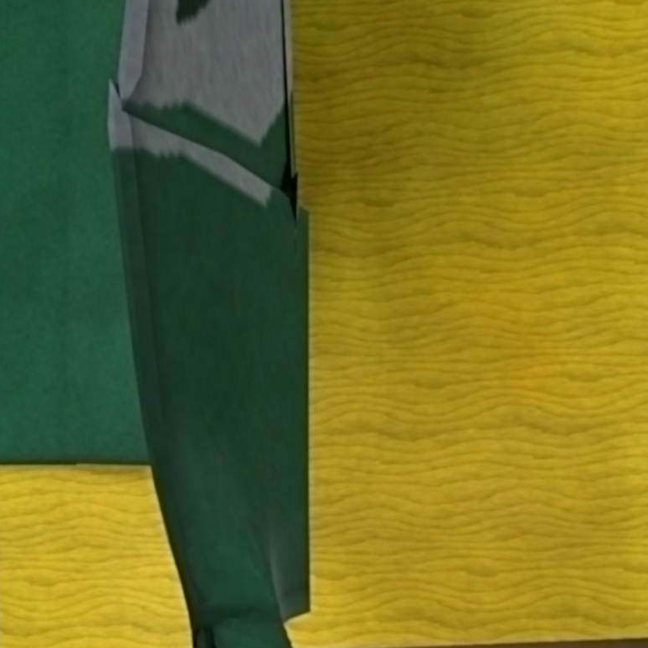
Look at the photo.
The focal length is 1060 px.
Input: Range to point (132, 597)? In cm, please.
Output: 45.9cm.
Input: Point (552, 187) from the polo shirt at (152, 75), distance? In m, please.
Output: 0.314m.
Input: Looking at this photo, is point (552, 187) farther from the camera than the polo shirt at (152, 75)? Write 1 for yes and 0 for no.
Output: 1
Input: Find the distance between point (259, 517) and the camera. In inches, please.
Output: 7.0in.
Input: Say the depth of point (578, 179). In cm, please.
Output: 45.4cm.
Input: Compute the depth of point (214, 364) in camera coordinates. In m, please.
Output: 0.181m.
